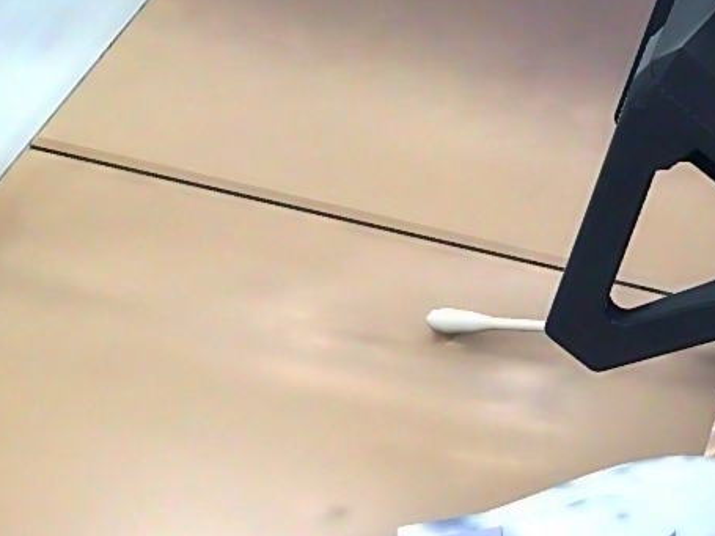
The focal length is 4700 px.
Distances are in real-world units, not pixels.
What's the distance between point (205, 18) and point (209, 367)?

0.152 metres

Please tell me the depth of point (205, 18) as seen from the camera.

1.205 metres

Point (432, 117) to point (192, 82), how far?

0.062 metres

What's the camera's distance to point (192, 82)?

1.179 metres

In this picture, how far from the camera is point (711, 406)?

1.071 metres

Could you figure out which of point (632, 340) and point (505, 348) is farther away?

Point (505, 348)

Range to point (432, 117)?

1.168 metres

